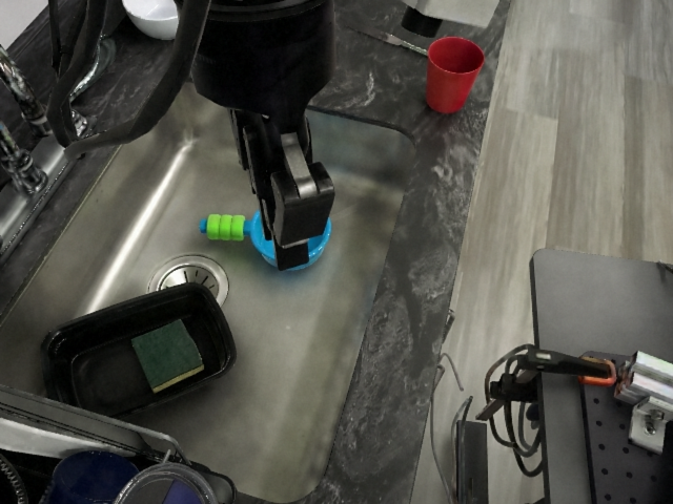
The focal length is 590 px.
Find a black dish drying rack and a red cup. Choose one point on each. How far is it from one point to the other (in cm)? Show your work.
Black dish drying rack: at (66, 416), depth ≈ 46.9 cm
Red cup: at (462, 67), depth ≈ 85.3 cm
Gap in the image plane ≈ 56.1 cm
Depth gap = 85.3 − 46.9 = 38.4 cm
Total distance = √(gap in the image plane² + depth gap²) = √(56.1² + 38.4²) = 68.0 cm
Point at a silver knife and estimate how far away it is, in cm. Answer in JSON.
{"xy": [387, 39], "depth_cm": 94.3}
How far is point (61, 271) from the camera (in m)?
0.76
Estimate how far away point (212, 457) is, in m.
0.72
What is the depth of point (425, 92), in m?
0.88
